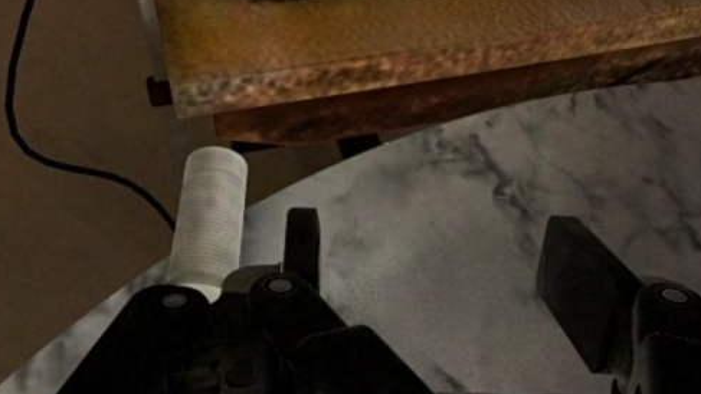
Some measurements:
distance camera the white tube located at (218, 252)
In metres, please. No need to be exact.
0.26 m or so.
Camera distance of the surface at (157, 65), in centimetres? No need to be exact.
49 cm or so.
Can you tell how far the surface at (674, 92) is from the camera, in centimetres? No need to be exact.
Roughly 38 cm from the viewpoint.
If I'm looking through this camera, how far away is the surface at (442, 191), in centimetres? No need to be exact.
Maybe 32 cm.
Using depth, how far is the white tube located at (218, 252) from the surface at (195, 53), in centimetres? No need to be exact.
Around 18 cm, point to point.
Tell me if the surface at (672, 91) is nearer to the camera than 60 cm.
Yes
